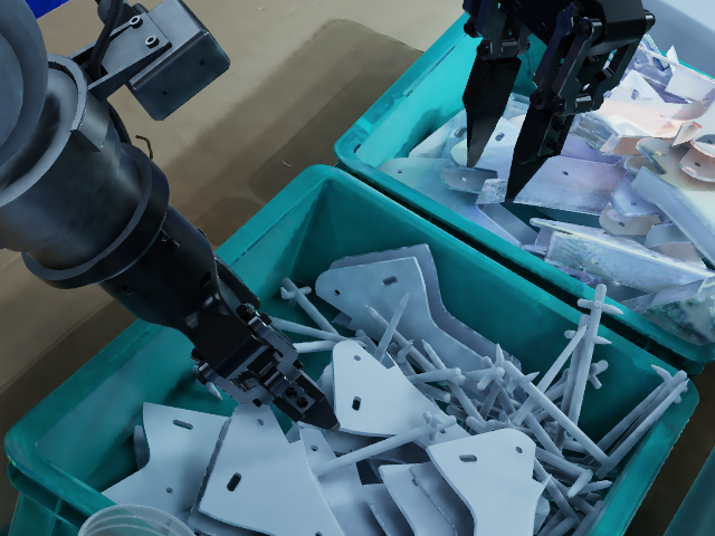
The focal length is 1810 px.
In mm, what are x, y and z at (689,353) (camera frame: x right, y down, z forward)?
(195, 50, 1066)

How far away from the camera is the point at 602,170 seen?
47.04 inches

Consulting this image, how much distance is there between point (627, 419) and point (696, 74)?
1.055ft

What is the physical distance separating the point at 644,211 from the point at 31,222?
0.500 m

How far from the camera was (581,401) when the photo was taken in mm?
1022

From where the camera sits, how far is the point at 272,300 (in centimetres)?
109.7

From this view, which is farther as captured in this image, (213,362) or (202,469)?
(202,469)

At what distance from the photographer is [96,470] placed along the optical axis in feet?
3.088

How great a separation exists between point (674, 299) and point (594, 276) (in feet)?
0.292

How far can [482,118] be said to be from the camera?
0.875 meters

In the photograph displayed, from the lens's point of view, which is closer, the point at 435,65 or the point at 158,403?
the point at 158,403

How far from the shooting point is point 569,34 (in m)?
0.796

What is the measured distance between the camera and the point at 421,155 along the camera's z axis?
4.040ft

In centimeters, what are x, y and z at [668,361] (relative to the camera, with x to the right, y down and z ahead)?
(18.6, 5.6, 108.4)

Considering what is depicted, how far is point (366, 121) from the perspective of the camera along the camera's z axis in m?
1.143

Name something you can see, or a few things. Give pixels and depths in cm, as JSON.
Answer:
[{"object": "long thin rod", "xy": [393, 441], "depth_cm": 96.5}, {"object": "white bracket", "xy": [485, 472], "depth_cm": 93.9}, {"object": "loose bracket", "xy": [607, 260], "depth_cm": 110.3}]

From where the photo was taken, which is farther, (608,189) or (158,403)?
(608,189)

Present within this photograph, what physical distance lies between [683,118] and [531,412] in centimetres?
28.9
